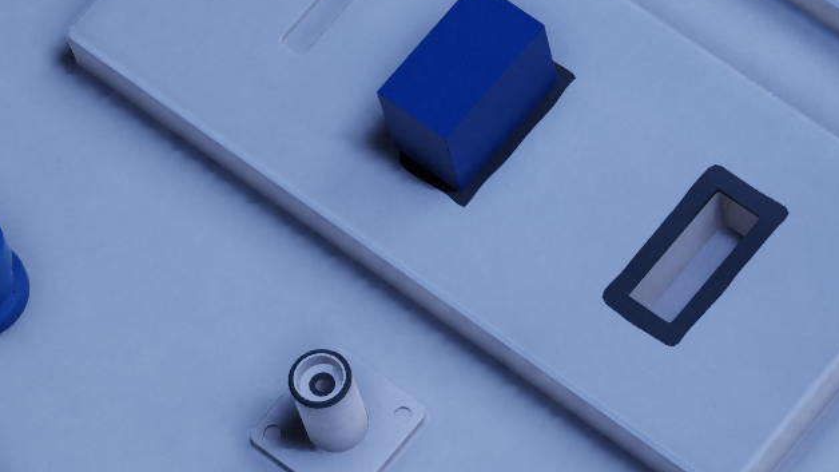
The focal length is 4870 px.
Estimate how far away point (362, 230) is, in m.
0.650
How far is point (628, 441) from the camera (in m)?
0.635
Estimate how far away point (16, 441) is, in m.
0.653
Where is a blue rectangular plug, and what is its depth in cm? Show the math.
Pixel: (460, 122)
Edge pixels: (407, 155), (530, 14)
Size in pixels = √((530 − 407)² + (155 − 14)²) = 187 px
True size ≈ 2.6 cm
Distance = focal length × true size ÷ size in pixels = 4870 × 2.6 ÷ 187 = 67.7 cm
